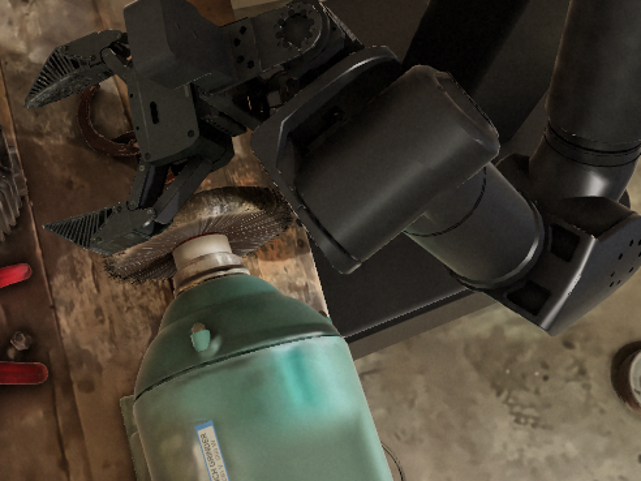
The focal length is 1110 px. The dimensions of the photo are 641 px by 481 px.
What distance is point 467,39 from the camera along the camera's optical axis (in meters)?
1.533

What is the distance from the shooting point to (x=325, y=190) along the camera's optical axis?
68.2cm

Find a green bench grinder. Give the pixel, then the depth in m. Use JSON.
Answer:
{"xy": [274, 468], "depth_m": 0.802}

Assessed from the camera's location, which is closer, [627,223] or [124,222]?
[124,222]

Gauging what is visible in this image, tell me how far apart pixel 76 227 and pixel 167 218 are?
2.66 inches

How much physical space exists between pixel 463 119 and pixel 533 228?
7.52 inches

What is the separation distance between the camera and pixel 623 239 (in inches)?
34.02

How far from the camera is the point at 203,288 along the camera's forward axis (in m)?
0.890

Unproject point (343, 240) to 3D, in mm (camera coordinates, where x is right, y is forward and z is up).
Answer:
(14, 687, 0)

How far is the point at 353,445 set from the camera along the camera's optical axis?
0.836 metres

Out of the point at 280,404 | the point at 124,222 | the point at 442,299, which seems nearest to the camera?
the point at 124,222

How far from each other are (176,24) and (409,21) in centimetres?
135.5

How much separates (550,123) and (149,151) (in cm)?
33.6

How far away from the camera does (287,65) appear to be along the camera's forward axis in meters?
0.699

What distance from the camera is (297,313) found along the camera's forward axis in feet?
2.850

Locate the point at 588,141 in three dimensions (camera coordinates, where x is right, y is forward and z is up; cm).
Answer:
(20.4, 87.5, 7.5)

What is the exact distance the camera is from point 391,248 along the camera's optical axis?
1827 mm

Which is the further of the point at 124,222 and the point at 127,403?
the point at 127,403
